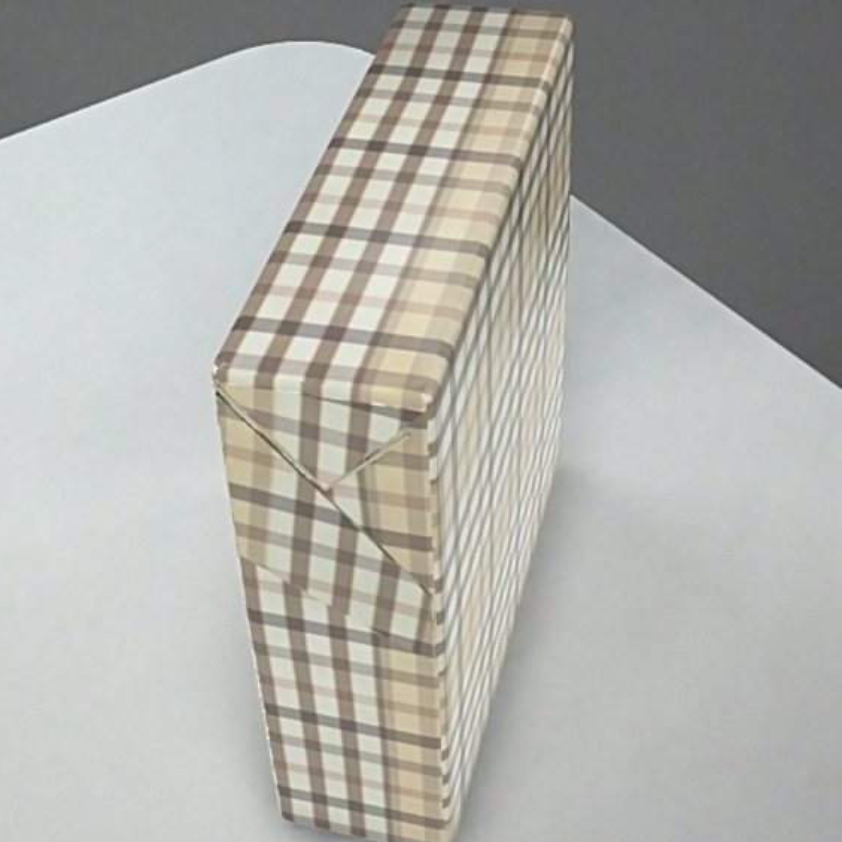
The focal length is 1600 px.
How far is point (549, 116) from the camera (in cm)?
25.3
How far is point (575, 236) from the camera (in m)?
0.390
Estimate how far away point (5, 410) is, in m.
0.362
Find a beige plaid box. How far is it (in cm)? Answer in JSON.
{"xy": [418, 212], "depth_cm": 22.7}
